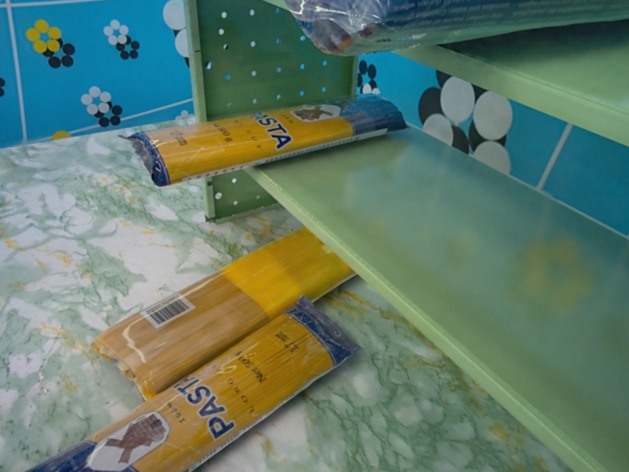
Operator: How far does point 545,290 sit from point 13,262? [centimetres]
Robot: around 50.4 centimetres
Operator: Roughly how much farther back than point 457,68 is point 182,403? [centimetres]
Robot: around 12.1 centimetres
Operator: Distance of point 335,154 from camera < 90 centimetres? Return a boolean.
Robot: true
